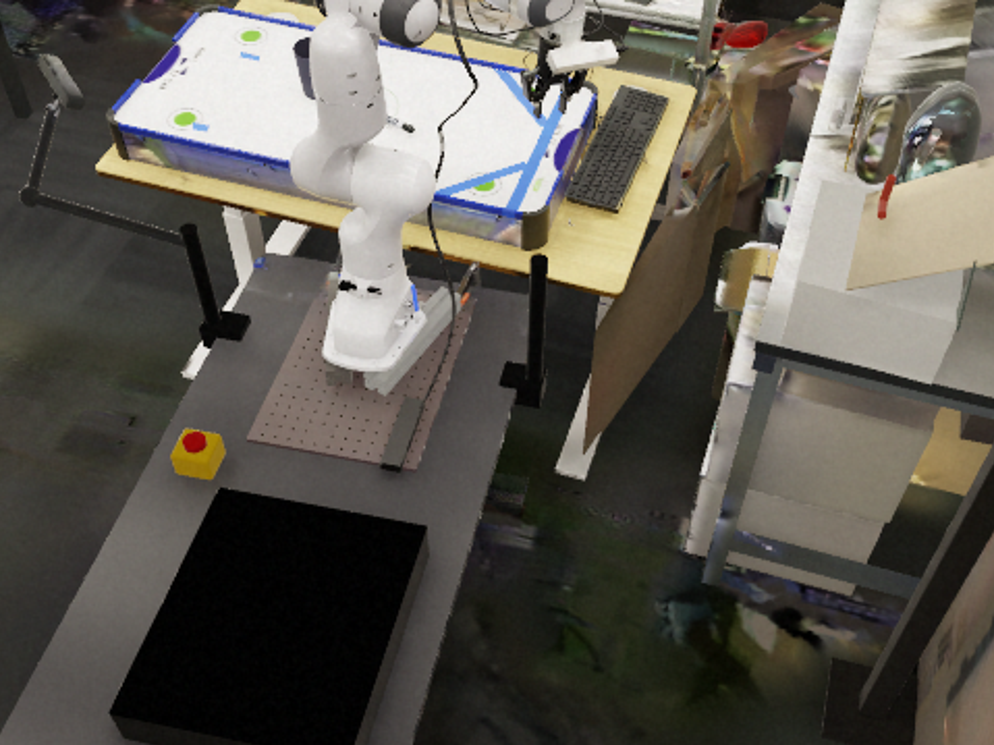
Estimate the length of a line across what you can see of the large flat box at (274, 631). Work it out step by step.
Real size ≈ 37.4 cm
Edges: (166, 596), (392, 670)
Apparent size = √((392 - 166)² + (670 - 596)²) = 238 px
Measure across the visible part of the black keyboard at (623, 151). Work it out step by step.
Real size ≈ 14.6 cm
Edges: (593, 137), (647, 163)
Apparent size = √((647 - 593)² + (163 - 137)²) = 60 px
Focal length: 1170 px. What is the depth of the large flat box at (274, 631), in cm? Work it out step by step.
Distance from the camera = focal length × real size / apparent size = 1170 × 37.4 / 238 = 183.9 cm
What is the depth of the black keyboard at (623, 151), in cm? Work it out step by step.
Distance from the camera = focal length × real size / apparent size = 1170 × 14.6 / 60 = 284.7 cm
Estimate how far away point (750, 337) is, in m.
2.473
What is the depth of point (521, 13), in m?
2.071
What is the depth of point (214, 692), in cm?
172.0
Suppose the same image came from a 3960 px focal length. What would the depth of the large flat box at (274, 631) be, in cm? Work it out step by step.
Distance from the camera = focal length × real size / apparent size = 3960 × 37.4 / 238 = 622.3 cm
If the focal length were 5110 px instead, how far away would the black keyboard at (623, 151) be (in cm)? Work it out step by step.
Distance from the camera = focal length × real size / apparent size = 5110 × 14.6 / 60 = 1243.4 cm
